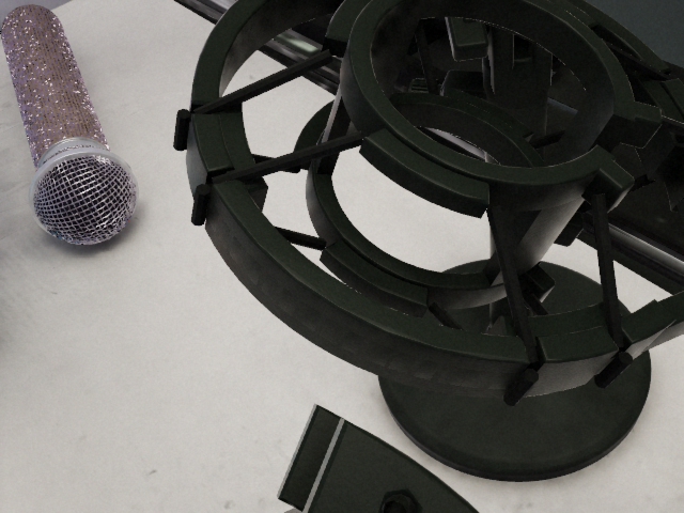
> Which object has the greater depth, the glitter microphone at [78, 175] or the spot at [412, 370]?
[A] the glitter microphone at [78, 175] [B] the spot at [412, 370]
A
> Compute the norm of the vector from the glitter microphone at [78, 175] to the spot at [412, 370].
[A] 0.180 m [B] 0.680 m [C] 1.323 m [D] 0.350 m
D
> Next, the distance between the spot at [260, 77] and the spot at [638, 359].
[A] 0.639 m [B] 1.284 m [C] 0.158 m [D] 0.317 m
D
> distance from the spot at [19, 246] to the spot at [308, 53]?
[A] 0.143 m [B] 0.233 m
B
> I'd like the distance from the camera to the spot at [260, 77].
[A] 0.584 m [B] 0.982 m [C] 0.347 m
A
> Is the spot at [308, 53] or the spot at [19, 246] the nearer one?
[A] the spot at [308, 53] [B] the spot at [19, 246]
B
